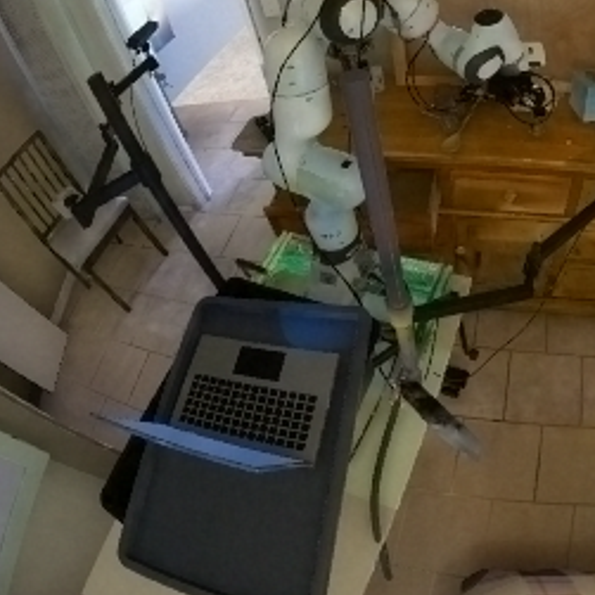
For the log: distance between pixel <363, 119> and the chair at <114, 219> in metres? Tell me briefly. Estimated: 2.060 meters.
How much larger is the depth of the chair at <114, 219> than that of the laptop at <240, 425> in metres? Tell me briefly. The gap is 1.382 meters.
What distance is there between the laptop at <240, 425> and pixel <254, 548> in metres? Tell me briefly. That's roughly 0.226 meters.
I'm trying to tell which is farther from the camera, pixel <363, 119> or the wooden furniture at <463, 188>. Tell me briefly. The wooden furniture at <463, 188> is further away.
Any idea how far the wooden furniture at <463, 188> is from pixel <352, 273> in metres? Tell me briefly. Looks like 0.552 meters.
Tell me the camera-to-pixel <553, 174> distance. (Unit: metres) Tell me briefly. It's roughly 1.109 meters from the lens.
